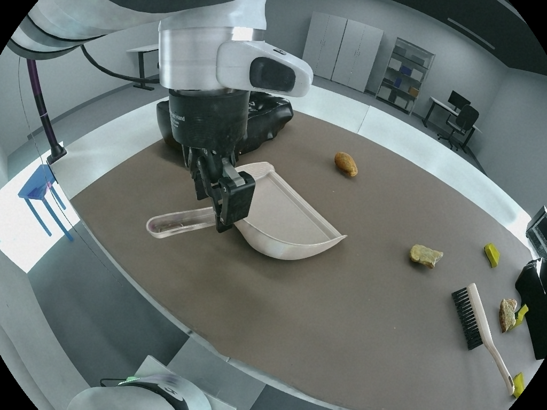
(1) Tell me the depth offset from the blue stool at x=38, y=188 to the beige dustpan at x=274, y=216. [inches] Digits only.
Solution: -11.1
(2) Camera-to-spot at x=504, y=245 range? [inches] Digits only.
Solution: 18.7
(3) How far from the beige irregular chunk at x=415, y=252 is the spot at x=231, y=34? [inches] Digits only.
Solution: 18.5
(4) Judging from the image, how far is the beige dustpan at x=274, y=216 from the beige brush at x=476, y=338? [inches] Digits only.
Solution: 19.5
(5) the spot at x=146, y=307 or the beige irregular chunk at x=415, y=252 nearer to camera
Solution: beige irregular chunk at x=415, y=252
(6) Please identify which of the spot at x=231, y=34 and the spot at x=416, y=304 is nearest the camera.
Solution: spot at x=231, y=34
